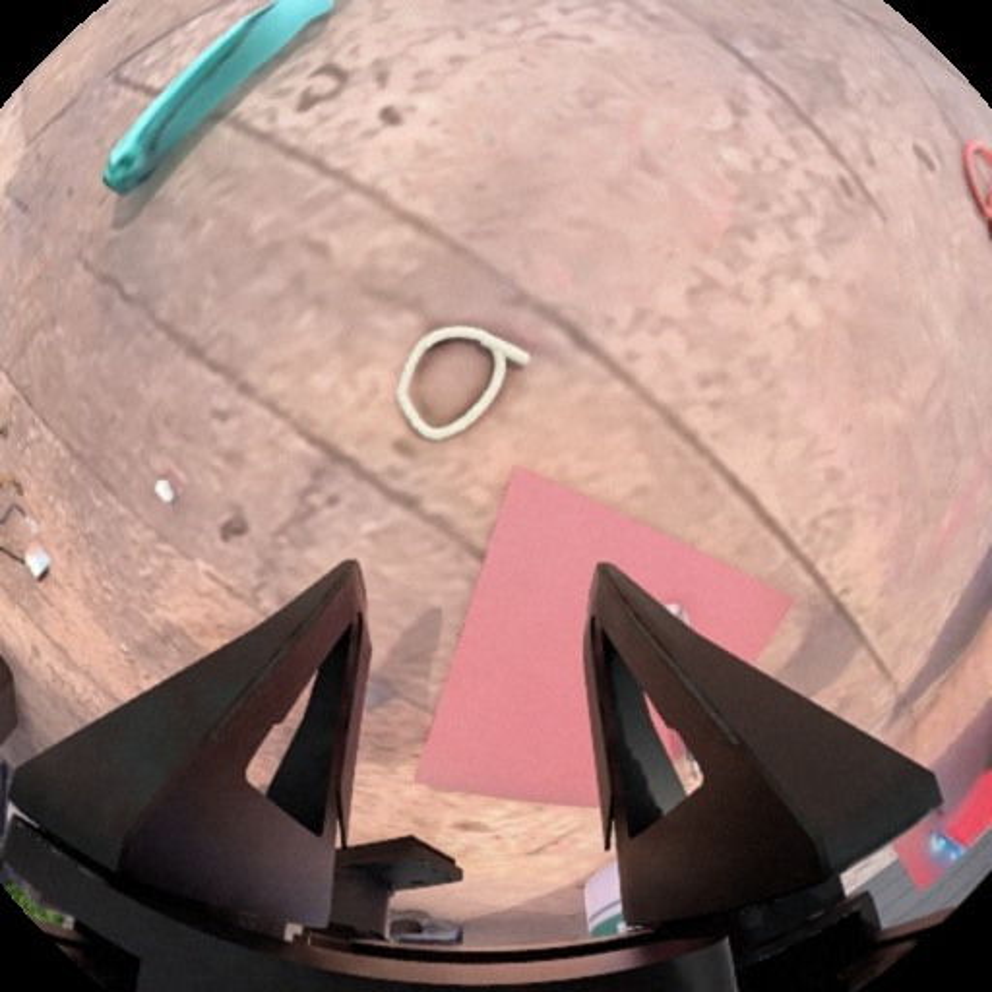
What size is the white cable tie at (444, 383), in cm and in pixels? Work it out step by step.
True size ≈ 4.8 cm
Edge pixels: (410, 422), (489, 333)
Apparent size = √((489 − 410)² + (422 − 333)²) = 119 px
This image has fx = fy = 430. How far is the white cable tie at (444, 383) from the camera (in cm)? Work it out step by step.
Distance from the camera = focal length × true size / apparent size = 430 × 4.8 / 119 = 17.3 cm
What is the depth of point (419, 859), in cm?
25.7
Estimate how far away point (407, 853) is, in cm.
25.9
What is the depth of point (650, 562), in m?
0.200
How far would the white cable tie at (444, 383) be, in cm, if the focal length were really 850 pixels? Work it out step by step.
Distance from the camera = focal length × true size / apparent size = 850 × 4.8 / 119 = 34.3 cm
